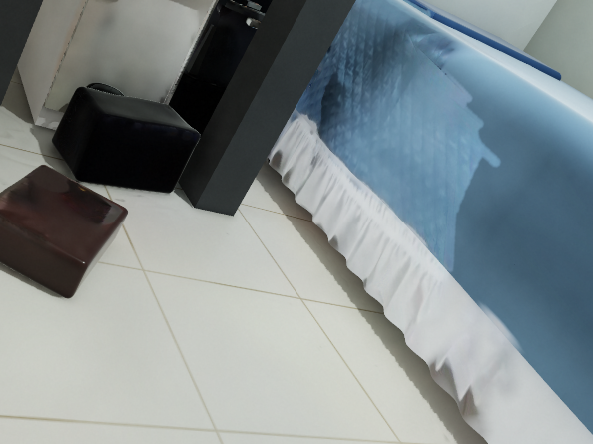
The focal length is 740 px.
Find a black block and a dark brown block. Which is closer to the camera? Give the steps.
Black block: pixel (154, 140), depth ≈ 197.5 cm
Dark brown block: pixel (54, 245), depth ≈ 143.3 cm
Comparison: 143.3 < 197.5
Closer to the camera: dark brown block
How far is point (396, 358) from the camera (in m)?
1.859
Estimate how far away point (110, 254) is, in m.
1.684
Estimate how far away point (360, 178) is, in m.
2.123
